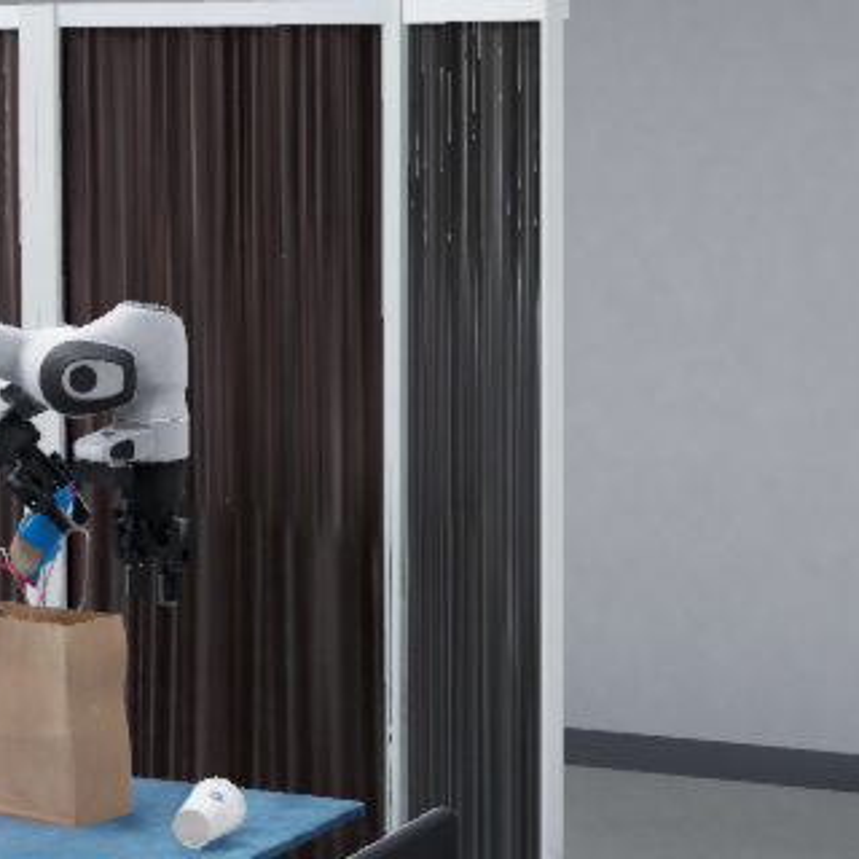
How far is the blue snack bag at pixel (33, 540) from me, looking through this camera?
around 434 centimeters
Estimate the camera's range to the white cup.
around 426 centimeters
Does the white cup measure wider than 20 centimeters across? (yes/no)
no
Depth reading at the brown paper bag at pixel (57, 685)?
around 435 centimeters
